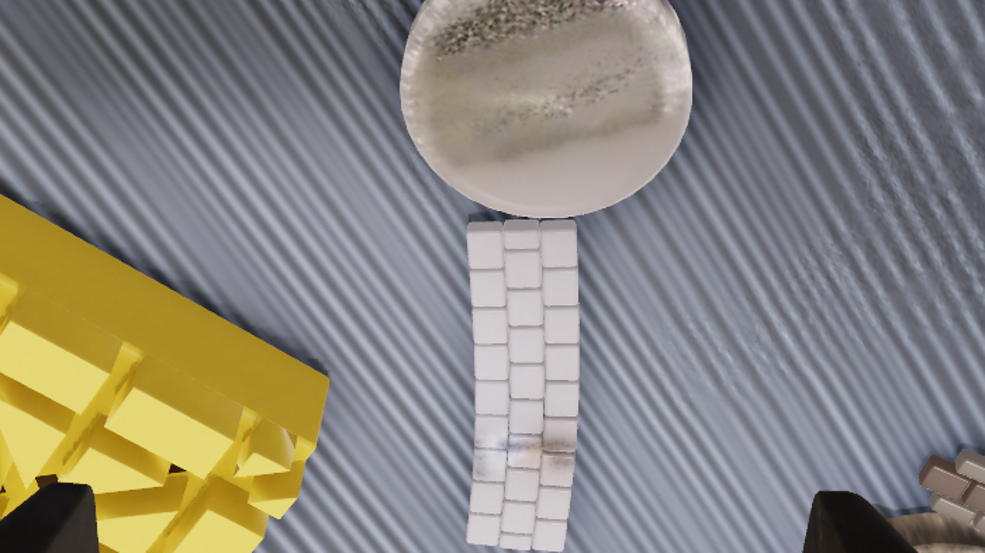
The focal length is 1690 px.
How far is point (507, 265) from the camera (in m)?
0.200
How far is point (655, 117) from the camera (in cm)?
18.5
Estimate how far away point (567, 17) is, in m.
0.179
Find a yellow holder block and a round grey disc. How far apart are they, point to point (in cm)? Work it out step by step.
Yellow holder block: pixel (121, 415), depth ≈ 19.3 cm
Round grey disc: pixel (521, 102), depth ≈ 18.4 cm
Gap in the image plane ≈ 5.8 cm
Depth gap = 19.3 − 18.4 = 0.9 cm
Distance = √(gap in the image plane² + depth gap²) = √(5.8² + 0.9²) = 5.9 cm
